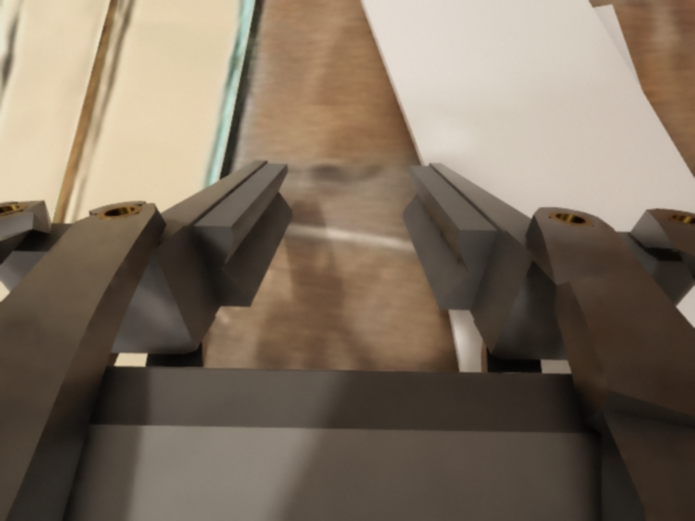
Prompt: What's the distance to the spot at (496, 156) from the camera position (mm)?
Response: ~105 mm

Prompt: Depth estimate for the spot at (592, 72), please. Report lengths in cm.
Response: ~10.4 cm

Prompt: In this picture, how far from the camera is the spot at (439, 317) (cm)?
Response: ~10.9 cm

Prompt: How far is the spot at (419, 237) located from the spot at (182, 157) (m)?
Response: ~0.127 m

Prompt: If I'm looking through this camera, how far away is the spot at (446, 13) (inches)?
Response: ~4.7 in

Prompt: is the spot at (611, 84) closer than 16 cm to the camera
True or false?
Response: True

